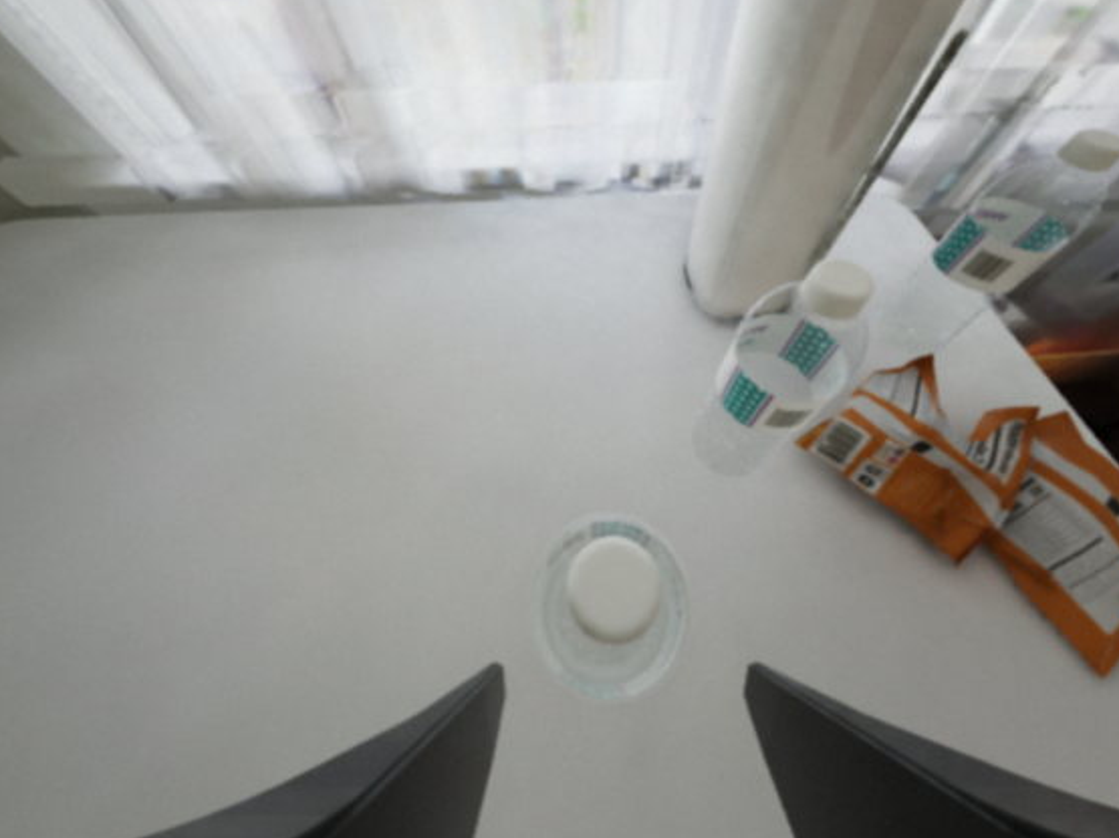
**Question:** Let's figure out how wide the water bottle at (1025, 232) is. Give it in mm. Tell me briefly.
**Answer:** The water bottle at (1025, 232) is roughly 64 millimetres across.

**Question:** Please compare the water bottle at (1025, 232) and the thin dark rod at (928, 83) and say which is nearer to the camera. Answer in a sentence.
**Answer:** Of the two, the water bottle at (1025, 232) and the thin dark rod at (928, 83), the one nearest the camera is the thin dark rod.

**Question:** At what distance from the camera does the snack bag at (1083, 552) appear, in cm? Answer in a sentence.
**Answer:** The distance from the camera to the snack bag at (1083, 552) is 27.9 centimetres.

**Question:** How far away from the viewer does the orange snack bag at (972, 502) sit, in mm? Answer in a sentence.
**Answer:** The orange snack bag at (972, 502) is at a depth of 290 millimetres.

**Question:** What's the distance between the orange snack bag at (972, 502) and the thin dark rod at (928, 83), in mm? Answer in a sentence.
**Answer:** distance from the orange snack bag at (972, 502) to the thin dark rod at (928, 83) is roughly 279 millimetres

